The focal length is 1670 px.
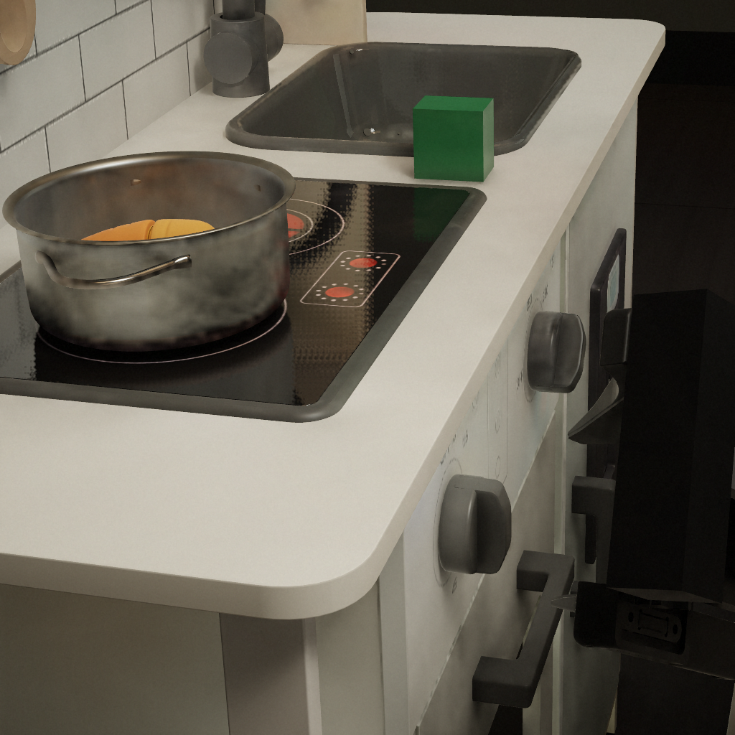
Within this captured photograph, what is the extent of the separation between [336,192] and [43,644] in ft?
0.965

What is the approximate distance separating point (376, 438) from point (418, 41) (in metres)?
0.622

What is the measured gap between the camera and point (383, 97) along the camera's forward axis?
1153 mm

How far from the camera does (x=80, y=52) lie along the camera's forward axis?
910 millimetres

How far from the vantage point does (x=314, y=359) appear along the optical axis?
2.196ft

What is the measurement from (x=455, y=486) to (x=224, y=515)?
138 mm

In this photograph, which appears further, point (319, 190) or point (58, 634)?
point (319, 190)

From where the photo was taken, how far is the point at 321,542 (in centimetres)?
54.3

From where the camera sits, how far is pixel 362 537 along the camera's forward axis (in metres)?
0.545

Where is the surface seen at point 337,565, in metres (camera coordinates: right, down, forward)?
(-0.009, 0.063, 0.530)

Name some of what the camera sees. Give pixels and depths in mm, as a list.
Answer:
- silver pot (203, 266): 660 mm
- green block (444, 141): 877 mm
- oven knob (545, 365): 821 mm

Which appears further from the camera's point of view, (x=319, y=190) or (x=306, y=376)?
(x=319, y=190)

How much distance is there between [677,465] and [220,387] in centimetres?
21.9

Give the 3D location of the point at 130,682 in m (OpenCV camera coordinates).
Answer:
(-0.097, 0.129, 0.683)

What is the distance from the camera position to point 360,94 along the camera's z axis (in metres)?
1.152

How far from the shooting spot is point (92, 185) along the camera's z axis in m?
0.747

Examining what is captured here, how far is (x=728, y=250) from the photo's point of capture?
234.8 centimetres

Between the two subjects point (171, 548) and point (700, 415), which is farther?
point (171, 548)
